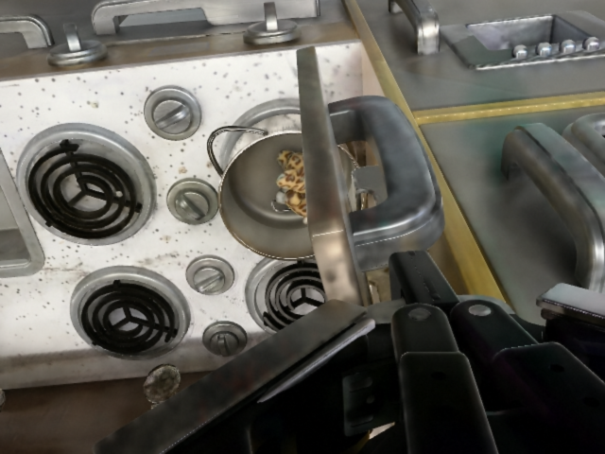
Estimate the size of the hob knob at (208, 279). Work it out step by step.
Real size ≈ 3.5 cm
Edges: (192, 279), (224, 279)
Size in the image = 224 - 192 = 32 px
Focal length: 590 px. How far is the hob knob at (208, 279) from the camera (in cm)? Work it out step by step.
Depth = focal length × real size / size in the image = 590 × 3.5 / 32 = 64.5 cm
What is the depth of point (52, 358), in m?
0.712
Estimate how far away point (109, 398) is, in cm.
70.8
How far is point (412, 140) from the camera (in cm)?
21.7
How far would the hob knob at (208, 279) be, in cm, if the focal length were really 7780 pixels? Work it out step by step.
Depth = focal length × real size / size in the image = 7780 × 3.5 / 32 = 850.9 cm
